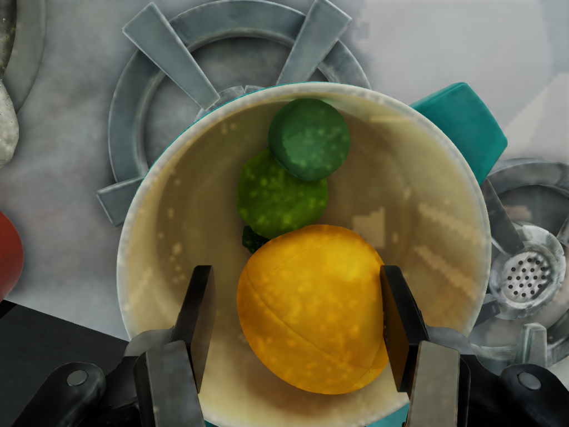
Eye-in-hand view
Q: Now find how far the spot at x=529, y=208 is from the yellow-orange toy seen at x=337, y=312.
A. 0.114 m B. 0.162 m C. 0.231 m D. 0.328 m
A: B.
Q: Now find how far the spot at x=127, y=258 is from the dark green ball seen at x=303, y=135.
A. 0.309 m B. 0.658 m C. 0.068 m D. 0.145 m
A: C.
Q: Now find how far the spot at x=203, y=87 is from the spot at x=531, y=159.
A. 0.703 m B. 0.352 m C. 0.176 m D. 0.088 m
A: C.
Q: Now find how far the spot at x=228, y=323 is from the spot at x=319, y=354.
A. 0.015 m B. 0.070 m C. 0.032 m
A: B.
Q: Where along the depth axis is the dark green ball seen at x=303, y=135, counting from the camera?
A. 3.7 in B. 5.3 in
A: B.
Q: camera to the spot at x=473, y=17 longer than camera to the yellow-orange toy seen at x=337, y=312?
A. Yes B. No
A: A.
